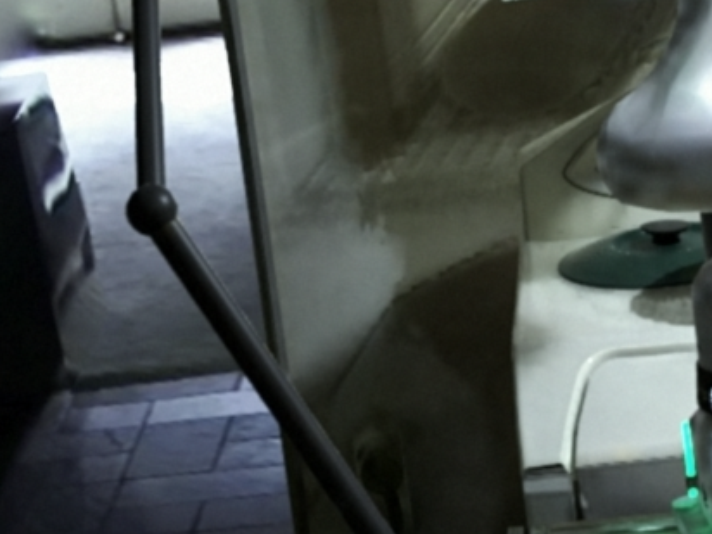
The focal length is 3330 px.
Question: Quick check: how far is the spot at pixel (294, 286) from the green pot lid at pixel (623, 261)? (Unit: meters) Round it. Digits only.
Answer: 0.7

Question: The spot at pixel (413, 287) and the green pot lid at pixel (623, 261): which is further from the camera?
Answer: spot at pixel (413, 287)

Question: Distance from the spot at pixel (368, 279) to the spot at pixel (156, 99)? (Unit: meters) Round it. Digits only.
Answer: 1.4

Question: Quick one: depth of the spot at pixel (156, 99)? (Unit: meters) Round it. Digits only.
Answer: 2.8

Question: Camera distance of the spot at pixel (294, 286)? (Unit: meters) Round it. Digits only.
Answer: 4.2

Question: What's the range from the camera to the spot at pixel (467, 310)? (Unit: meters) Round it. Digits only.
Answer: 4.2

Question: Camera distance of the spot at pixel (363, 90)? (Unit: meters) Round it. Digits only.
Answer: 4.1

Question: How far away from the viewer does the spot at pixel (438, 469) sit? (Unit: meters) Round it. Digits only.
Answer: 4.2

